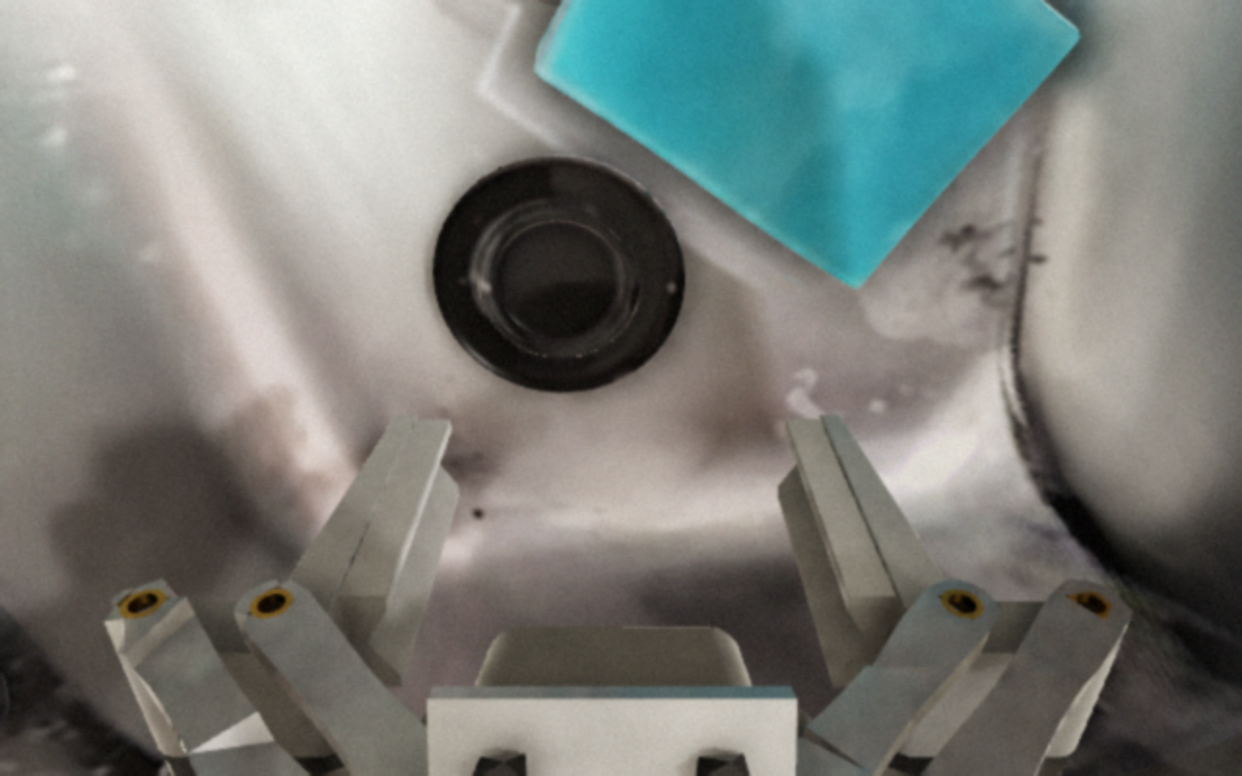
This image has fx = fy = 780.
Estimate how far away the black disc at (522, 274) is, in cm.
25.1
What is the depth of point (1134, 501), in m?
0.228
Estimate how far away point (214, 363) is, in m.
0.227
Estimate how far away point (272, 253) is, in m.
0.237
